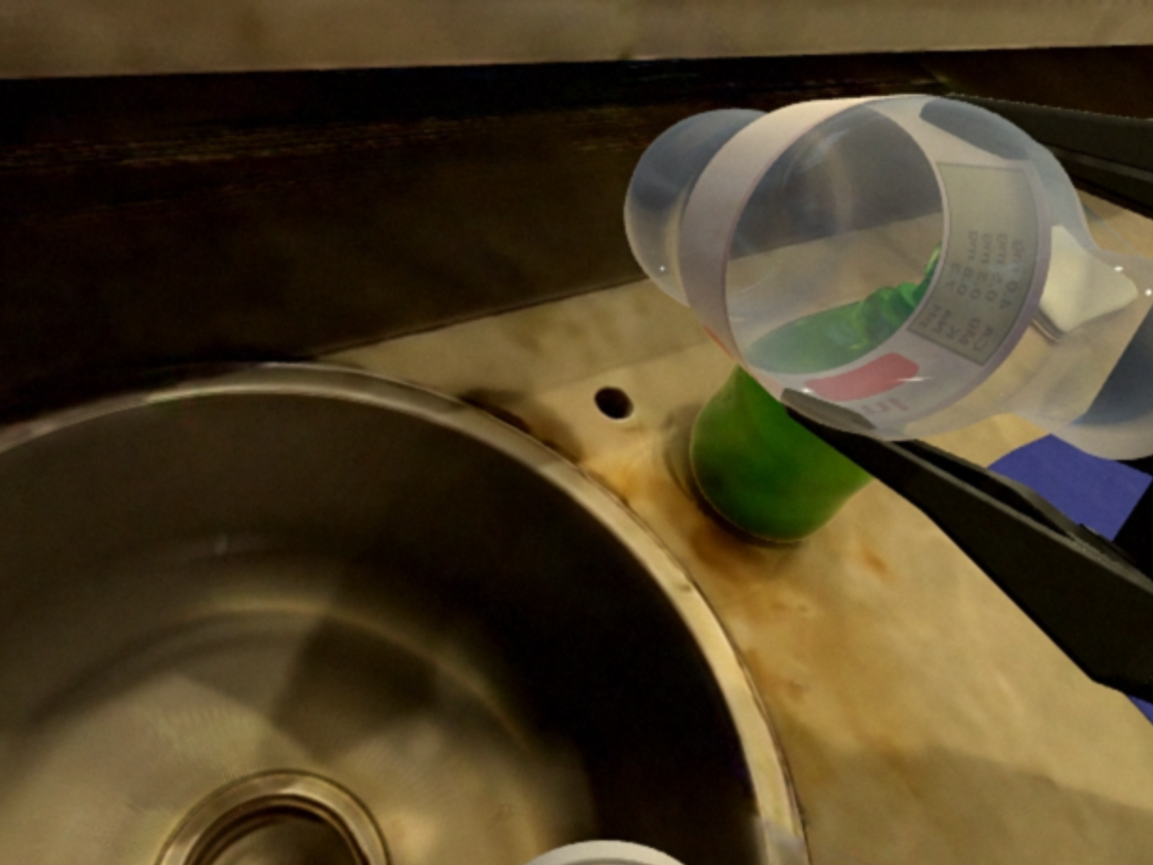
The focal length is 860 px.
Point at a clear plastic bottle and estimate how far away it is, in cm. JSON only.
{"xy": [884, 302], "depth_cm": 14.1}
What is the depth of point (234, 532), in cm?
46.4
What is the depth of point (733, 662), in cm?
38.9
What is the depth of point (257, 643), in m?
0.478
